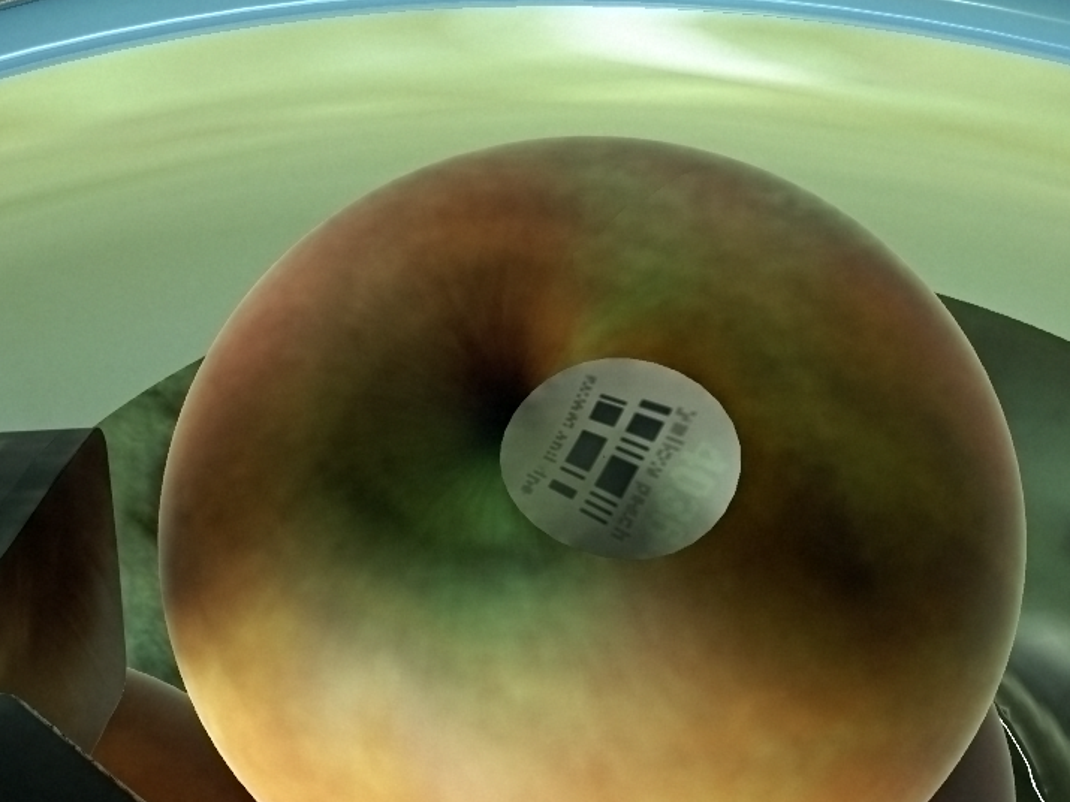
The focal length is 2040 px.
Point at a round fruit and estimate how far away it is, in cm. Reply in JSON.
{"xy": [548, 569], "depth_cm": 13.3}
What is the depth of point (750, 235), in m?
0.15
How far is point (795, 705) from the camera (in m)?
0.14
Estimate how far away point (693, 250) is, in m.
0.14
